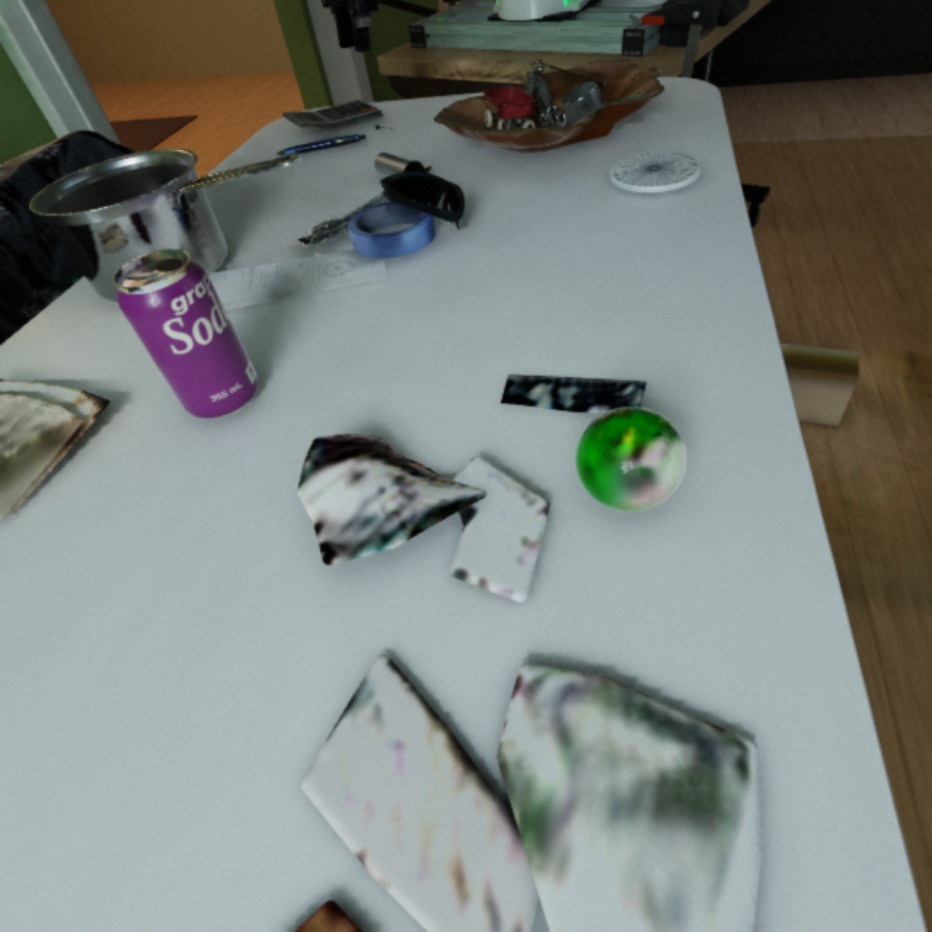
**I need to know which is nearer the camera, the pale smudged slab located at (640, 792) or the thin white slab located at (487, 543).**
the pale smudged slab

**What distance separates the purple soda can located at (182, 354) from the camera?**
approx. 44.5 centimetres

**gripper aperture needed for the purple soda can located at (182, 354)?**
approx. 6.5 centimetres

